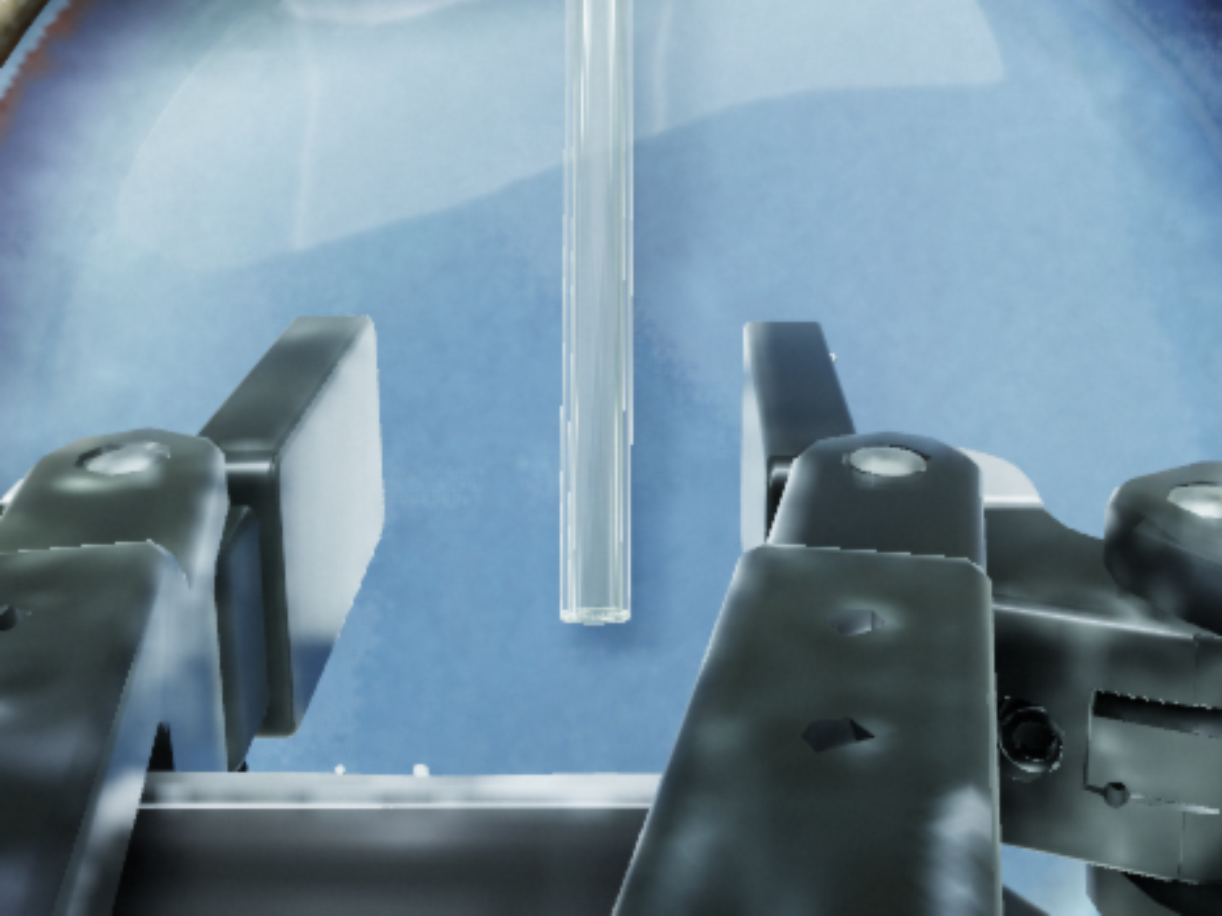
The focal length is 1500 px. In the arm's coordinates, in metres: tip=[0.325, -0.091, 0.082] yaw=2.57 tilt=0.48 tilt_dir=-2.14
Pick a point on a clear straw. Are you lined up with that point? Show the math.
Clear straw: at (605, 574)
Where the gripper would land: (593, 486)
Offset right in the picture ≈ 0.001 m
Offset up in the picture ≈ -0.011 m
Picture right, in the arm's axes = (cos(yaw), sin(yaw)) = (cos(2.57), sin(2.57)) = (-0.841, 0.541)
Picture up, in the arm's axes = (-sin(yaw), cos(yaw)) = (-0.541, -0.841)
Move = offset right × picture right + offset up × picture up = 0.001 × (-0.841, 0.541) + (-0.011) × (-0.541, -0.841) = (0.005, 0.010) m
Target = tip + move = (0.325, -0.091) + (0.005, 0.010) = (0.330, -0.081) m
Length of the move = √(0.005² + 0.010²) = 0.011 m
Lined up (within 0.02 m)? 0.011 < 0.02, so yes
